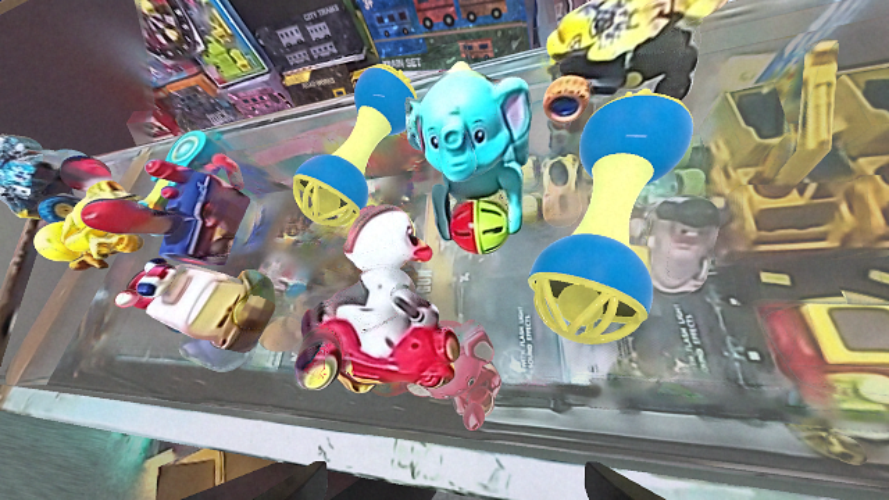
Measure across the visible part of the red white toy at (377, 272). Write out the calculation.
Physical size ~ 12.2 cm
Edges: (377, 205), (377, 384)
Size in pixels = 384 - 205 = 179 px
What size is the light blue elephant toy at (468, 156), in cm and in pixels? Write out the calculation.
Physical size ~ 10.9 cm
Edges: (468, 65), (468, 252)
Size in pixels = 252 - 65 = 187 px
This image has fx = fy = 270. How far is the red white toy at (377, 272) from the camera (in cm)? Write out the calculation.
Depth = focal length * physical size / size in pixels = 270 * 12.2 / 179 = 18.4 cm
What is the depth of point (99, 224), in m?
0.21
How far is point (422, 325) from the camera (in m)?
0.16
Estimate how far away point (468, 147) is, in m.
0.12
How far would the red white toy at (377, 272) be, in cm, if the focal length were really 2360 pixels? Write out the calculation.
Depth = focal length * physical size / size in pixels = 2360 * 12.2 / 179 = 160.8 cm
